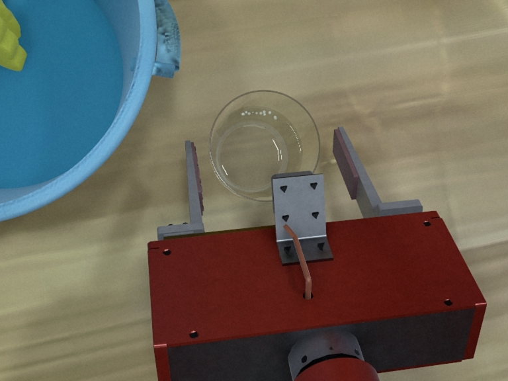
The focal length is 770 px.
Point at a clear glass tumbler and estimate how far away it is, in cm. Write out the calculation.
Pixel: (266, 122)
Endpoints: (215, 176), (308, 111)
Size in pixels = √((308 - 215)² + (176 - 111)²) = 113 px
Real size ≈ 7.7 cm
Distance = focal length · real size / size in pixels = 770 · 7.7 / 113 = 52.5 cm
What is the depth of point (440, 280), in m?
0.390
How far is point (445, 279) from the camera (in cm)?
39.0
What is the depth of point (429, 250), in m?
0.407
